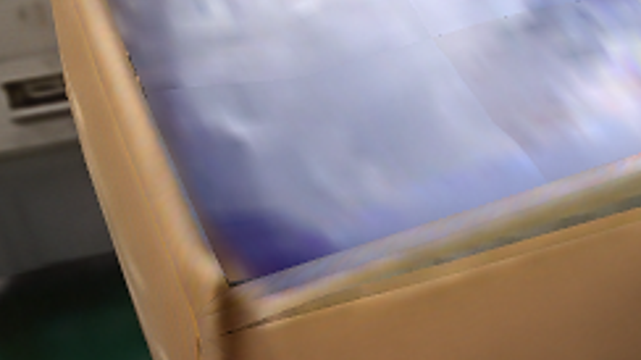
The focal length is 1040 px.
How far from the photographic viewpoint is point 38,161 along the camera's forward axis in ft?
3.974

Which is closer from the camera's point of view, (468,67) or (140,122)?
(140,122)

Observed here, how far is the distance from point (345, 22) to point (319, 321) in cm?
17.5

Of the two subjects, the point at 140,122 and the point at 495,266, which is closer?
the point at 495,266

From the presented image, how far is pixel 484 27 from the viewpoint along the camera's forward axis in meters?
0.438

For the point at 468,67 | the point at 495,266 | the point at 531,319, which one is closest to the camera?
the point at 495,266

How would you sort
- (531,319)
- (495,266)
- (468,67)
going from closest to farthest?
(495,266), (531,319), (468,67)

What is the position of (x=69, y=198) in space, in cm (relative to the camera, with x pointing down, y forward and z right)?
(2.1, 126.9, -29.9)

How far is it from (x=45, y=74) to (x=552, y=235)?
33.92 inches

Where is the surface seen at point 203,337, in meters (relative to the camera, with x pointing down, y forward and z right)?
(0.045, 0.305, -0.033)

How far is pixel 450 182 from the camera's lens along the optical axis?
368 mm

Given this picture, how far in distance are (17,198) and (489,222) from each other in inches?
40.34

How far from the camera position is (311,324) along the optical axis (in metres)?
0.311

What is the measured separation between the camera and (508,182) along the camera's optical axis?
0.367m

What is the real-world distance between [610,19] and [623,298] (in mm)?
155

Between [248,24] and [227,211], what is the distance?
5.42 inches

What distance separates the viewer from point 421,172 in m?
0.377

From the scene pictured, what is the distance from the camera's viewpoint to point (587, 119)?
399mm

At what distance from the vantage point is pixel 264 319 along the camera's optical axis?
1.010 feet

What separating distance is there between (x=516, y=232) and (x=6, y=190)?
1.013 meters

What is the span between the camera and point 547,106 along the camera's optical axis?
15.95 inches

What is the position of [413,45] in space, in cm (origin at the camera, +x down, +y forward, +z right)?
(-5.6, 43.3, 3.9)
